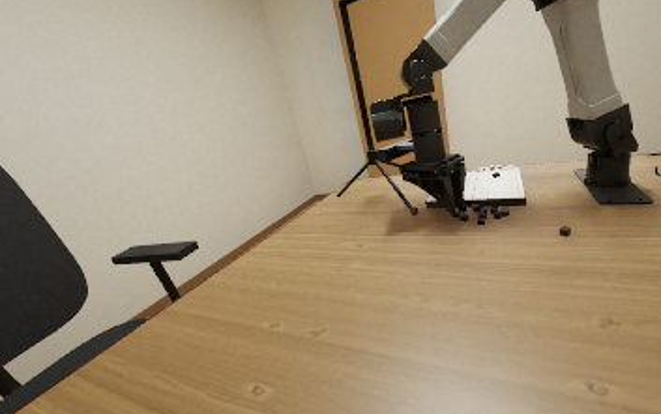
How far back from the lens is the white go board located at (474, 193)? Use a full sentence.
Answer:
Seen from the camera, the white go board located at (474, 193) lies at a depth of 53.3 cm.
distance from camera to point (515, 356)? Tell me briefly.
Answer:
The z-distance from the camera to point (515, 356) is 22.6 cm.
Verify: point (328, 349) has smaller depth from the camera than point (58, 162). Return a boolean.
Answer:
True
